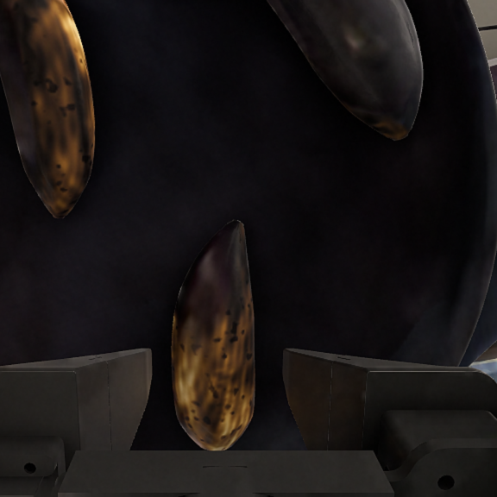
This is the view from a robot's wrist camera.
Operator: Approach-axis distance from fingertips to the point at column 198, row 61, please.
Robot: 2.2 centimeters.
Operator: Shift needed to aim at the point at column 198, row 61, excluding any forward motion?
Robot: 0.7 centimeters to the left, then 10.3 centimeters up.
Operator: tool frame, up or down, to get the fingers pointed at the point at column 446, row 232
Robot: Up.
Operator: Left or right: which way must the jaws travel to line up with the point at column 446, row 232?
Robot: Right.
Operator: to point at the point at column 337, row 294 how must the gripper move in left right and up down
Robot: 4.7 centimeters to the right, then 1.7 centimeters up.
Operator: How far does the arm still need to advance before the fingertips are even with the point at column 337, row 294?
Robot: 2.2 centimeters.
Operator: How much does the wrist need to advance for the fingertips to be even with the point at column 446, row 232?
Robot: 1.6 centimeters.
